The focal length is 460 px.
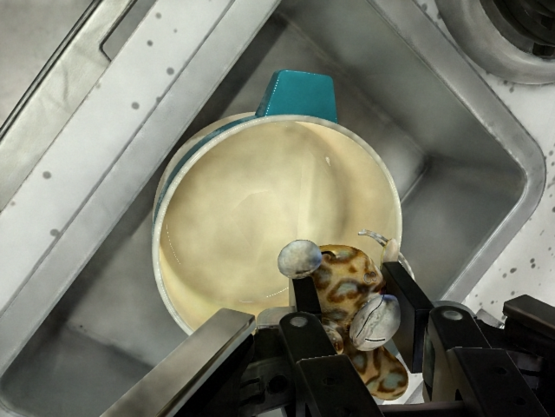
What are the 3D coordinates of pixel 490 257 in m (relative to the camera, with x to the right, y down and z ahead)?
(0.114, 0.026, 0.247)

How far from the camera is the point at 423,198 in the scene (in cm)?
29.2

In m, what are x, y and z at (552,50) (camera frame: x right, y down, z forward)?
(0.125, -0.071, 0.209)

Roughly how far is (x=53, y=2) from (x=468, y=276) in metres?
0.655

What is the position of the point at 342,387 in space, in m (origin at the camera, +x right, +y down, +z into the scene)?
(0.013, 0.035, 0.090)

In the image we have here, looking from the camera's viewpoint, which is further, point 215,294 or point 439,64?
point 215,294

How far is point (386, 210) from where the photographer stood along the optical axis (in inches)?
9.48

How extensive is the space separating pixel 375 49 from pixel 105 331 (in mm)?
212

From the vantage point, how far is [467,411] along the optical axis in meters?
0.093

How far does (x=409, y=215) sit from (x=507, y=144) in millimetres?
79

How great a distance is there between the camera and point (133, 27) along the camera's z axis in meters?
0.678

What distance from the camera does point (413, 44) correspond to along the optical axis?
20.0 cm

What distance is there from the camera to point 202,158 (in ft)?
0.827

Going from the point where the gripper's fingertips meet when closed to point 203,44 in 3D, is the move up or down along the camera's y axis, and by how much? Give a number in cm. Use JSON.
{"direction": "up", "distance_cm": 9.0}

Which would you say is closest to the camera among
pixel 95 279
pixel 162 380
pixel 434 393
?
pixel 162 380

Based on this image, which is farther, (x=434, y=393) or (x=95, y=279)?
(x=95, y=279)

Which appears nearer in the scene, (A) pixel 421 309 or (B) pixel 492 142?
(A) pixel 421 309

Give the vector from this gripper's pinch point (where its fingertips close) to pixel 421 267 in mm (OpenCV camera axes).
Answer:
(58, 6, 95)

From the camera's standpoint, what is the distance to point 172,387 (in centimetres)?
9.1

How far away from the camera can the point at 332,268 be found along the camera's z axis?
0.493 ft

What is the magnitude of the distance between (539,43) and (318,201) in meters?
0.137

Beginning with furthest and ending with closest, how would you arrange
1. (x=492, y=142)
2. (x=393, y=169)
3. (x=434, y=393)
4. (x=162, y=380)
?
(x=393, y=169)
(x=492, y=142)
(x=434, y=393)
(x=162, y=380)

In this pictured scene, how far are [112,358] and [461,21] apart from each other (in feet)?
0.812

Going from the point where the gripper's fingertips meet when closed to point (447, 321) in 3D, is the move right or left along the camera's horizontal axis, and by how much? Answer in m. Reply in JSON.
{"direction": "right", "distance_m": 0.020}

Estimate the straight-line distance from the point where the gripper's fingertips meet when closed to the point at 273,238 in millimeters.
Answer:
112

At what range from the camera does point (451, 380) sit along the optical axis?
0.104m

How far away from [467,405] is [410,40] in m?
0.156
